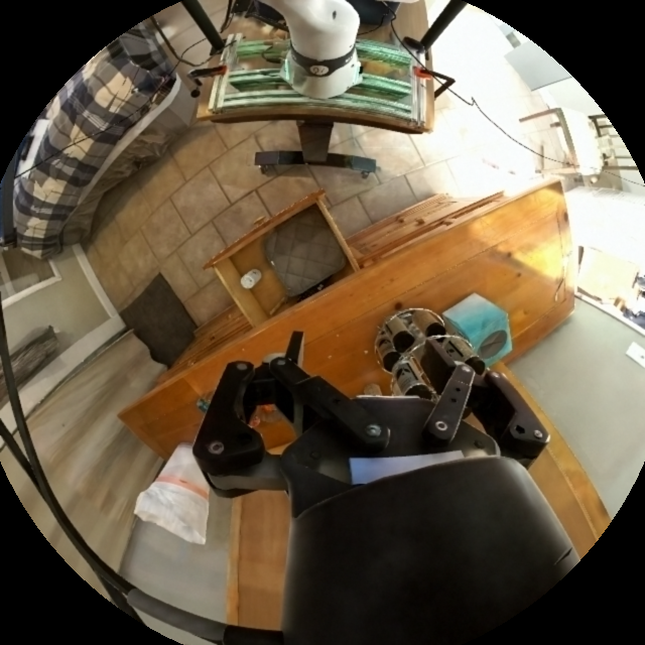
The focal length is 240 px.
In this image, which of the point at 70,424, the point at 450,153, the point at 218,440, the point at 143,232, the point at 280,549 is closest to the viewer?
the point at 218,440

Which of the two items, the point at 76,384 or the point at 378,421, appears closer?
the point at 378,421

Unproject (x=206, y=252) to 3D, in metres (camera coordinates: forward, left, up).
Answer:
(1.284, 0.692, 0.416)

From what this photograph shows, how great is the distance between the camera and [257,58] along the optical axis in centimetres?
33.3

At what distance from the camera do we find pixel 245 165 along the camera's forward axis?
1092 millimetres

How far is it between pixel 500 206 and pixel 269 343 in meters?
0.662

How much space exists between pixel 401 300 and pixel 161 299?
1529 mm

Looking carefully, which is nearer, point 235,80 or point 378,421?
point 378,421

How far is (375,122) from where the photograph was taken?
1.510ft

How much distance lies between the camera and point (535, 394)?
1.635 ft

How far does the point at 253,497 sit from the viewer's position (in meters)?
0.585

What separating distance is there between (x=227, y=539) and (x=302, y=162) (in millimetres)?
1618

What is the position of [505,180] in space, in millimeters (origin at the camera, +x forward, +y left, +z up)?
(1110, -1242, 962)

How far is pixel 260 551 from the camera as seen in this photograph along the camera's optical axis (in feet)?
1.385

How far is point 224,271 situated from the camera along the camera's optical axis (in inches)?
25.42

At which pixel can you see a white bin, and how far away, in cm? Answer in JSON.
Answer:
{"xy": [182, 492], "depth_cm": 52.7}

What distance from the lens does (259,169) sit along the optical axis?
3.638 ft

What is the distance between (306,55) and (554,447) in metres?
0.888
